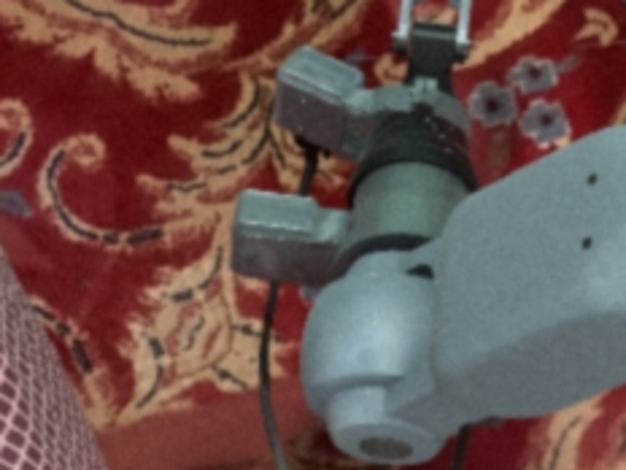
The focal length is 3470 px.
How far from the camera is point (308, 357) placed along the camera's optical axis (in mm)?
1705

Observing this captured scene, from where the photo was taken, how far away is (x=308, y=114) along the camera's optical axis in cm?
183.6

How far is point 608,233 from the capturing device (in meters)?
1.535

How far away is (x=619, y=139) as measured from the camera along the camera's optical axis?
5.121 ft

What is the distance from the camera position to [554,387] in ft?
5.291

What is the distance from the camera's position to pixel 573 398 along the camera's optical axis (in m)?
1.623

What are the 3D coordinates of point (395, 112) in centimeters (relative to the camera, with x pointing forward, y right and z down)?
(180.9, 4.3, -6.4)

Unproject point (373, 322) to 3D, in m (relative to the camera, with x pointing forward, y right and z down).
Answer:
(1.684, 0.029, 0.042)

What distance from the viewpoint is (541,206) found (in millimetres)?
1587

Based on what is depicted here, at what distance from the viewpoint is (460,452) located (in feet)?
5.550

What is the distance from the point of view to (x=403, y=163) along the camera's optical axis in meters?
1.776
